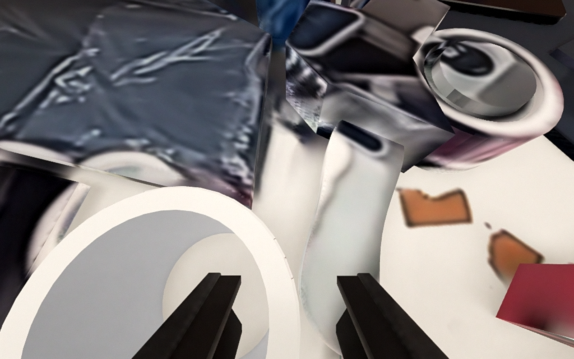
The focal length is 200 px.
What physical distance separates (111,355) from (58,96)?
0.218 metres

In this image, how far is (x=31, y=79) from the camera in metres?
0.188

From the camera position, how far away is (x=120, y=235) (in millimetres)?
82

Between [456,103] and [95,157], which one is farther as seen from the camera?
[95,157]

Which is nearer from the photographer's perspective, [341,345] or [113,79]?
[341,345]

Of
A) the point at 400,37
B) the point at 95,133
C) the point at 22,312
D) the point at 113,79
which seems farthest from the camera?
the point at 113,79

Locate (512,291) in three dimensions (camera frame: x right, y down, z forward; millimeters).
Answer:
(146, 73, 131)

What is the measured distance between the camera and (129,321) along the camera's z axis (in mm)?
103

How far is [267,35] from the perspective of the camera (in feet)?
0.690

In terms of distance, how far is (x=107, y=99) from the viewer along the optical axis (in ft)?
0.587

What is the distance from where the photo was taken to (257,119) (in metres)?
0.171

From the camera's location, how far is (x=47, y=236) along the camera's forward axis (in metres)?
0.125

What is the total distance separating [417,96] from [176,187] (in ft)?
0.469

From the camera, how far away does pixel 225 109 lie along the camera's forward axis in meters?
0.175

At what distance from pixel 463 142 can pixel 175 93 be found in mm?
225

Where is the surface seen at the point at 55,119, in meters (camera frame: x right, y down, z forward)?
(-0.196, -0.051, 0.171)

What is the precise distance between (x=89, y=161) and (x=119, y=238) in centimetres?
11.8

